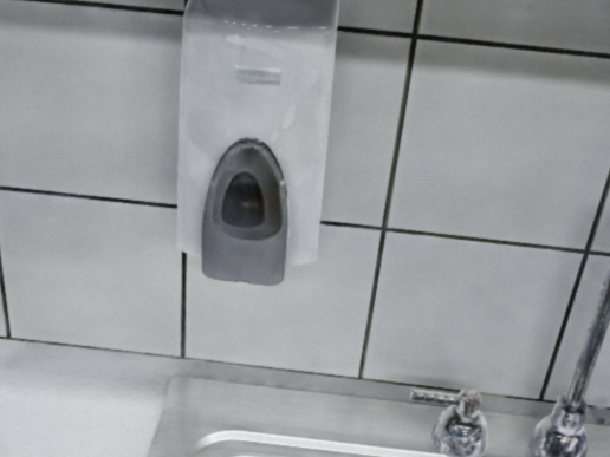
<question>Tell me the distance between the camera and the dispenser lever @ (239, 253). Give it in metres.</question>
<answer>0.764m</answer>
<question>How far is the tap spout @ (591, 345) from where the picture was taken in metres?</question>
<answer>0.826m</answer>
<question>Can you see whether the spot at (271, 320) or the spot at (181, 6) is farther from the camera?</question>
<answer>the spot at (271, 320)</answer>
<question>Going by depth from the camera, is the spot at (315, 438) the nearer one relative to the spot at (212, 132)?</question>
<answer>no</answer>
<question>Could you estimate how far the spot at (466, 214) is from the camera in metres?</question>
<answer>0.855m</answer>
<question>Which is farther from the spot the photo was taken from, the spot at (519, 80) or the spot at (326, 377)?</question>
<answer>the spot at (326, 377)</answer>
<question>Next, the distance between the tap spout @ (591, 345) and the spot at (181, 6). Give it in metres.</question>
<answer>0.493m</answer>
